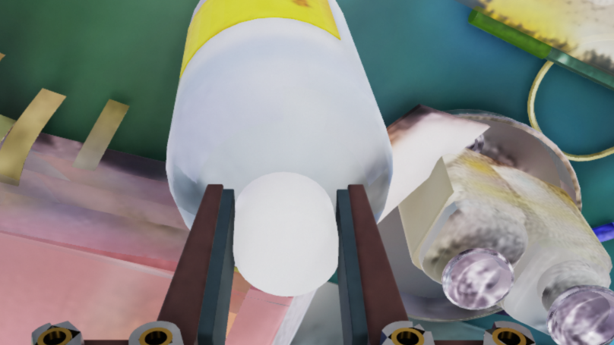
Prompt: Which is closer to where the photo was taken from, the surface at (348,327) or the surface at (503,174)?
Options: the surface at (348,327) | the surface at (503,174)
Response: the surface at (348,327)

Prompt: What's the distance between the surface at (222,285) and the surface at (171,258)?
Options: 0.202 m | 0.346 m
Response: 0.202 m

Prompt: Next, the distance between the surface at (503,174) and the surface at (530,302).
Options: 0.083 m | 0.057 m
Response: 0.083 m

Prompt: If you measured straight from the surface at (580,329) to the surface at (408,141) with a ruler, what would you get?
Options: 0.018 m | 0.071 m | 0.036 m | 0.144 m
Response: 0.144 m

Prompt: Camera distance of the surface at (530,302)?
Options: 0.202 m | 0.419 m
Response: 0.419 m

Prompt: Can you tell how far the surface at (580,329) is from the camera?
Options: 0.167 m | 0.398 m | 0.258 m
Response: 0.398 m

